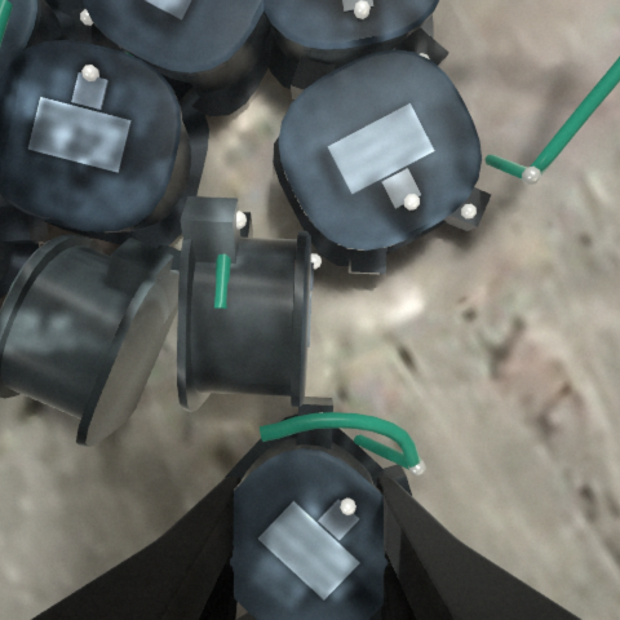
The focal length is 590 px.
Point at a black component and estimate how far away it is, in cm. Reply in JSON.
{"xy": [286, 531], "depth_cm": 10.6}
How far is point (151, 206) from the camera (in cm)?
10.5
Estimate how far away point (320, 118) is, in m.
0.10
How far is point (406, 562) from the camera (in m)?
0.09
